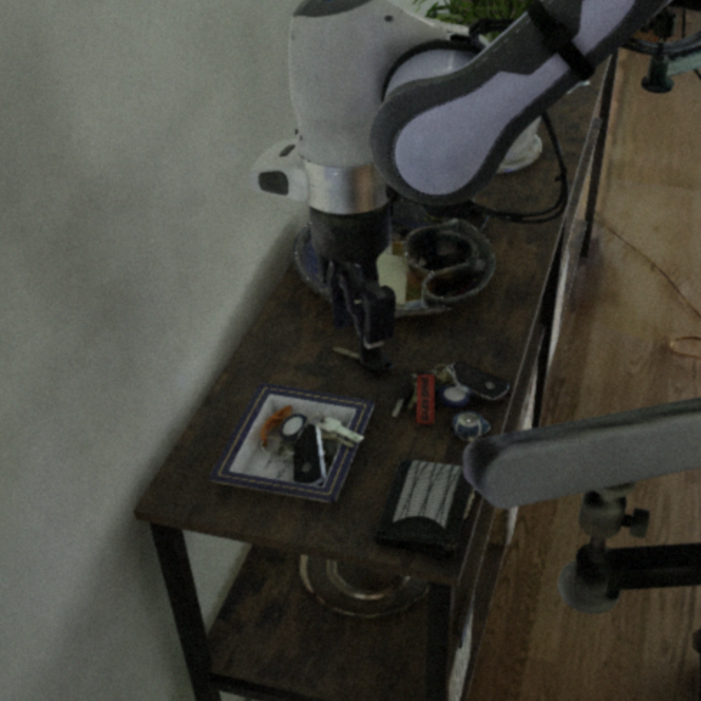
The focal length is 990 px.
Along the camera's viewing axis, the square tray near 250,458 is 112.4 cm out.
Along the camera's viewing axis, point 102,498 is 102.8 cm out.
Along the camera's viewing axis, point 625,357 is 241.3 cm out.
